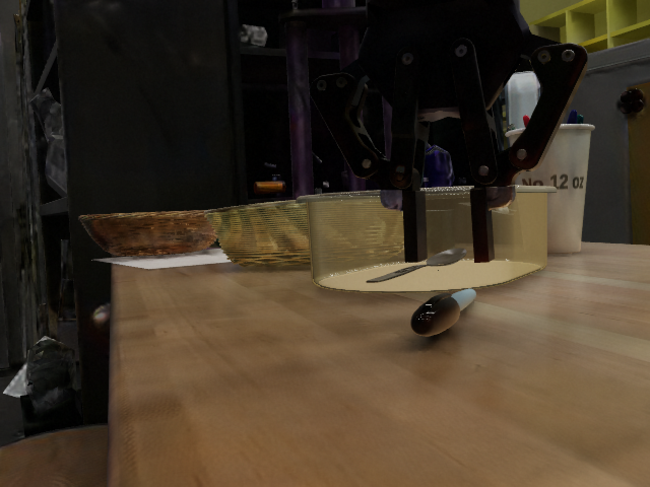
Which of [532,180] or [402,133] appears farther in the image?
[532,180]

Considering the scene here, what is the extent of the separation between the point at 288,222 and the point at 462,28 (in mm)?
346

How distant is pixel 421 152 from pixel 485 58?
5.8cm

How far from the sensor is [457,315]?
28.5cm

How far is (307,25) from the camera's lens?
49.48 inches

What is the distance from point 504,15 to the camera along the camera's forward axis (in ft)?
0.945

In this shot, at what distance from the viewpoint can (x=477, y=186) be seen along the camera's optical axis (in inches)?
11.84

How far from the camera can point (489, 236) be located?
303 millimetres

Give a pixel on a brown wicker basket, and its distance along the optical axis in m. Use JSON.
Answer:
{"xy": [140, 228], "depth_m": 0.857}

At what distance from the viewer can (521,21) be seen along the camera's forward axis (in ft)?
0.944

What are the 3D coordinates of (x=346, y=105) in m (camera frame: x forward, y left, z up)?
(0.319, -0.011, 0.071)

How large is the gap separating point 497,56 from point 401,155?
0.208ft

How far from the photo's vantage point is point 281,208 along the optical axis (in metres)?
0.607

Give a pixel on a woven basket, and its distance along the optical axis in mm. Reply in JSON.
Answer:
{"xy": [258, 229], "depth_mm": 623}

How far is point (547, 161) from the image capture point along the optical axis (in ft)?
2.114

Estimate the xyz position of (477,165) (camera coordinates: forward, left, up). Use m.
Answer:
(0.295, -0.072, 0.037)

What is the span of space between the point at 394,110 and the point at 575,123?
411 millimetres

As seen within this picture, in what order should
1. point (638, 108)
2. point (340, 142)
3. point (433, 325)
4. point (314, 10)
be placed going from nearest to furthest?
point (433, 325) < point (340, 142) < point (314, 10) < point (638, 108)
